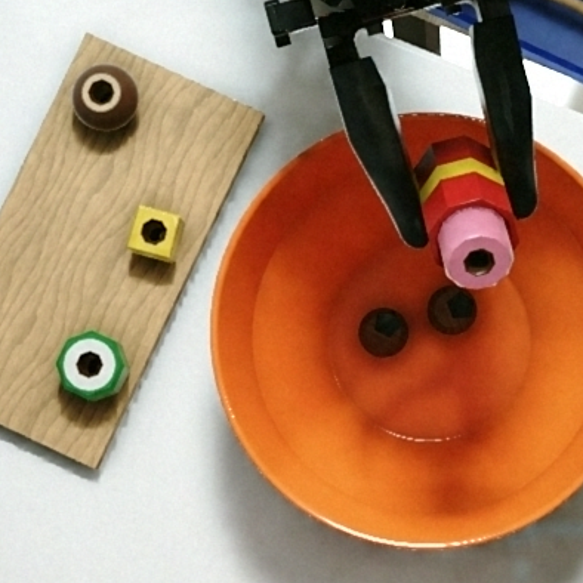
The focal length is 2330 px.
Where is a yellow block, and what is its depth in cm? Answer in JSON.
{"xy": [151, 219], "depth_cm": 87.4}
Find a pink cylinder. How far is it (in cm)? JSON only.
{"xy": [486, 253], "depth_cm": 74.4}
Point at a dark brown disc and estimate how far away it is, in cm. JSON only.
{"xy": [446, 314], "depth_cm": 87.9}
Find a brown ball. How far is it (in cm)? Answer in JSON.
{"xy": [96, 74], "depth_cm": 87.6}
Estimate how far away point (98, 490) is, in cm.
88.9
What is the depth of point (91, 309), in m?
0.887
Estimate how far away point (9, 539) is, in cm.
88.8
